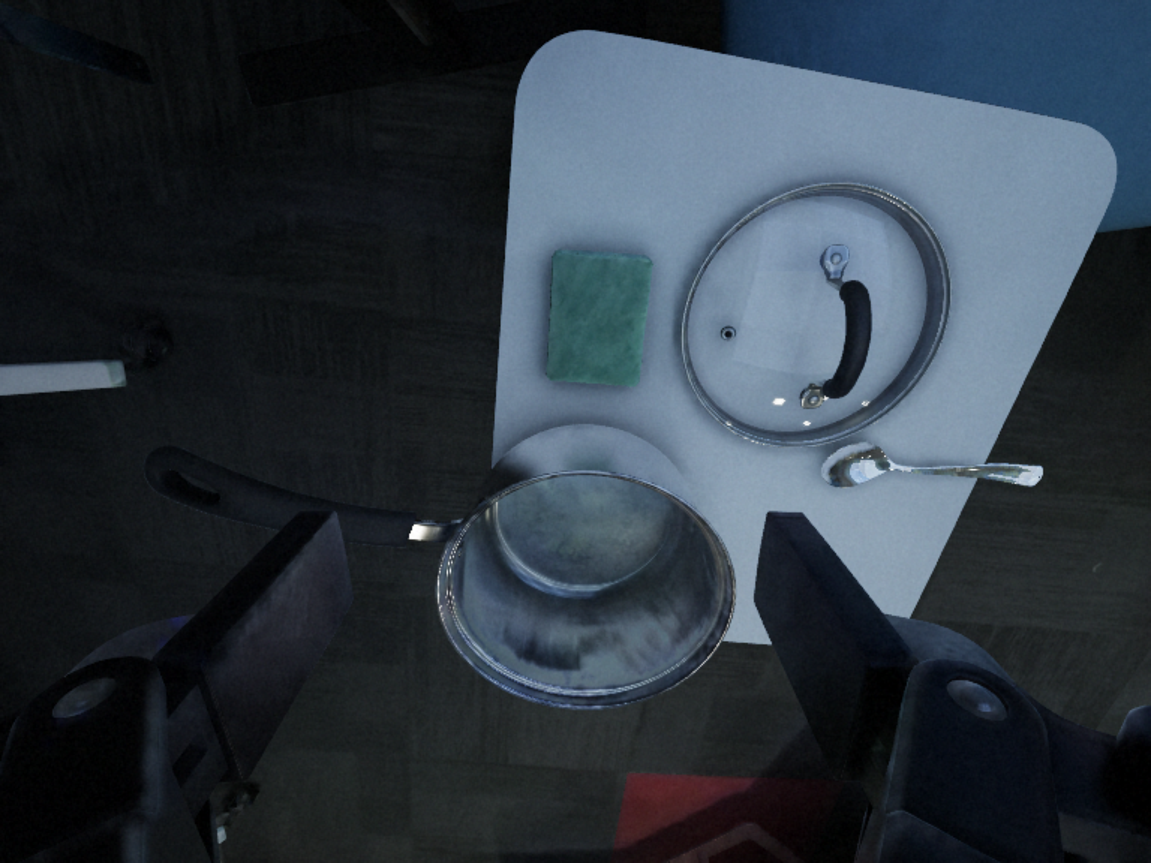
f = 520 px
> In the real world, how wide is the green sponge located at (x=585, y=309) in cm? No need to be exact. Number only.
6
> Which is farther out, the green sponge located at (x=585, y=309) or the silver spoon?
silver spoon
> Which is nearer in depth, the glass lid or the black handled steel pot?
glass lid
